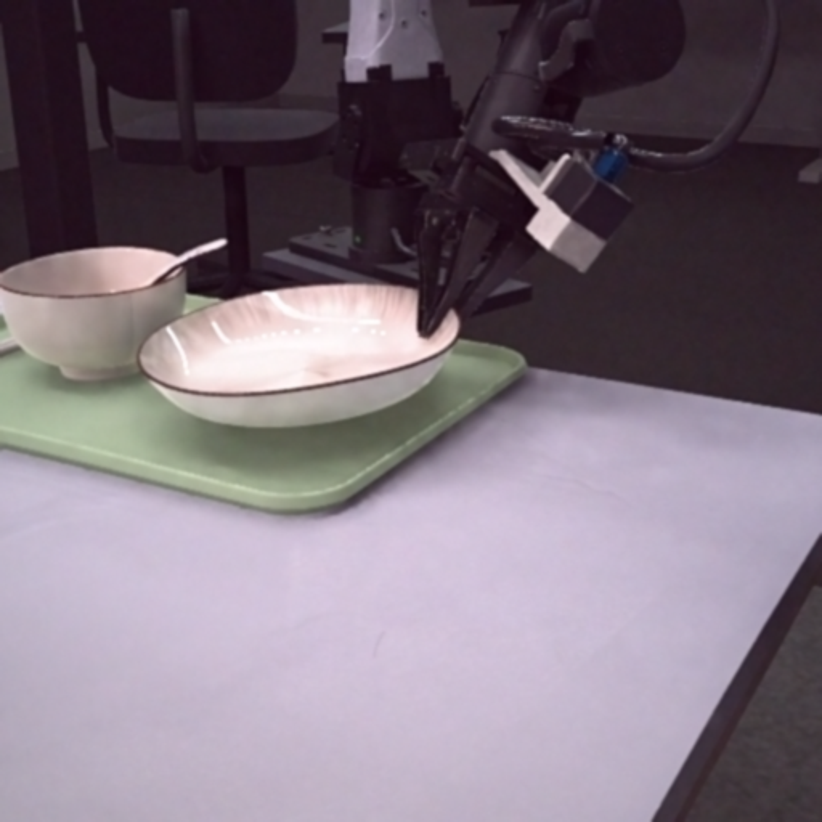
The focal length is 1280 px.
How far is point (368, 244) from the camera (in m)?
0.99
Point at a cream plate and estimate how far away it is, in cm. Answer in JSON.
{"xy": [337, 368], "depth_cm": 72.5}
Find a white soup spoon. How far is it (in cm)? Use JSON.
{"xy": [167, 273], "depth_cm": 80.2}
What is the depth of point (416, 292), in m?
0.77
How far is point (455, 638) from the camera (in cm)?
51.9
